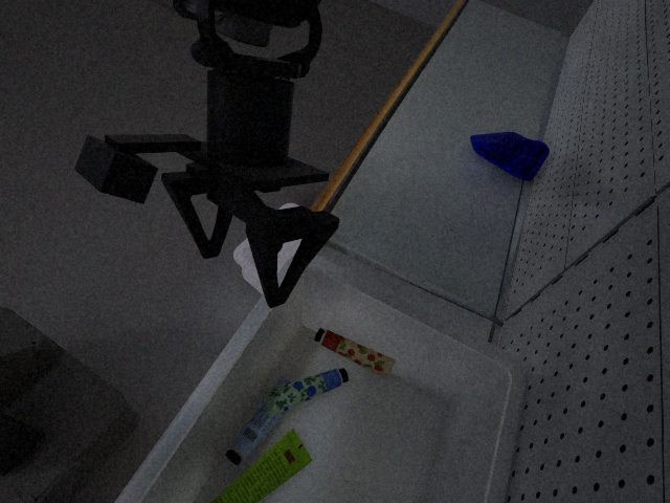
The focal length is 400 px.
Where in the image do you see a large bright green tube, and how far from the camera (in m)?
[272, 462], 0.478 m

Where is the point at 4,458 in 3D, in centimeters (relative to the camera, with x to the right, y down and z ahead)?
(-84.0, 52.6, 102.7)

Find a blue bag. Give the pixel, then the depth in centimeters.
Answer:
[488, 146], 85.6 centimeters

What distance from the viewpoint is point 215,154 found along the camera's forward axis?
26.7cm

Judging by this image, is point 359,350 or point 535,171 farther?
point 535,171

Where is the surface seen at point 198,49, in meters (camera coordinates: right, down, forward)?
(-0.080, -0.118, 0.236)

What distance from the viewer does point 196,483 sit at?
0.452 meters

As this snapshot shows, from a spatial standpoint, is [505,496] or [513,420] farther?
[513,420]

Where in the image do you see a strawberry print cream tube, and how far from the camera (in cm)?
[355,351], 57.0 cm

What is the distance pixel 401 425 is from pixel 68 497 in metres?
1.162

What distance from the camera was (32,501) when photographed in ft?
3.418

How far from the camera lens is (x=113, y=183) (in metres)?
0.213

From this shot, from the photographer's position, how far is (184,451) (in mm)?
399

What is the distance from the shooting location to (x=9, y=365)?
1.099m

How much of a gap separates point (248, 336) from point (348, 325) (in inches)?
6.16

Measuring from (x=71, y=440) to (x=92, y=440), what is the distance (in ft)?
0.181

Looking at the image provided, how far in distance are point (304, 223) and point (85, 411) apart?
4.118ft

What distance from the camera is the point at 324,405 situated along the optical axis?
544 millimetres

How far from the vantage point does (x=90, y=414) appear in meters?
1.175

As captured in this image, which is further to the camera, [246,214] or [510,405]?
[510,405]

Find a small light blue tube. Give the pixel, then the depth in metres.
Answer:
[248, 441], 0.484 metres
